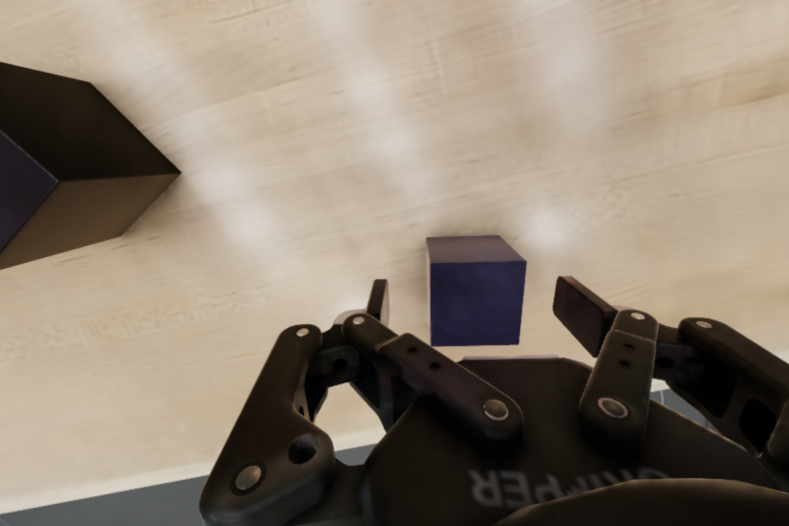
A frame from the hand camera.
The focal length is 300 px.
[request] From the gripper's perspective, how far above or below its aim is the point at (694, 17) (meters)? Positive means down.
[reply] -0.138
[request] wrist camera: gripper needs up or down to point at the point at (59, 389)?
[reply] down
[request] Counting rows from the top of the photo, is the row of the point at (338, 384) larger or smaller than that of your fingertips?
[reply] larger
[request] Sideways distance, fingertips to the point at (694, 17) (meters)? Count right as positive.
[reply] 0.122
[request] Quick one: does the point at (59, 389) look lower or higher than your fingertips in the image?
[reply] lower
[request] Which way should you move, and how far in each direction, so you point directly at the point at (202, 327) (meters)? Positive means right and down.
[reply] (-0.186, 0.055)
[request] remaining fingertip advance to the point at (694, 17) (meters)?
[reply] 0.039
